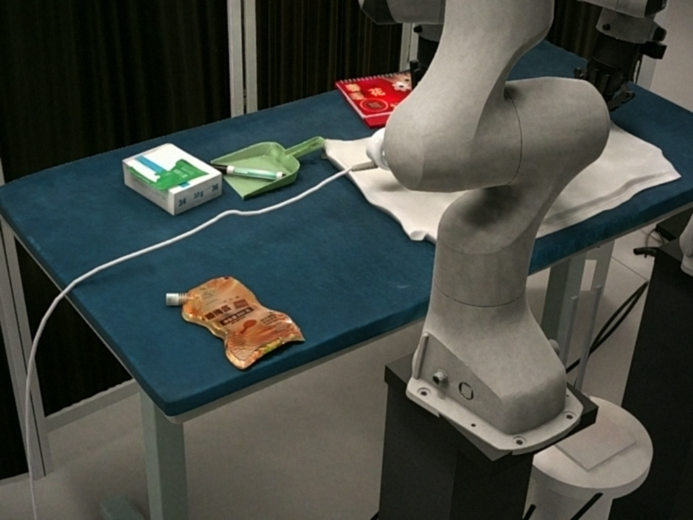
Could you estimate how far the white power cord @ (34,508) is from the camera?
1.70 m
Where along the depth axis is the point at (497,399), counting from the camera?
1.28 m
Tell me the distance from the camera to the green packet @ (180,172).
1.74 m
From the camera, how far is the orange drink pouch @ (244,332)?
1.46 m
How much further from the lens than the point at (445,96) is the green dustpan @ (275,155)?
0.72 m
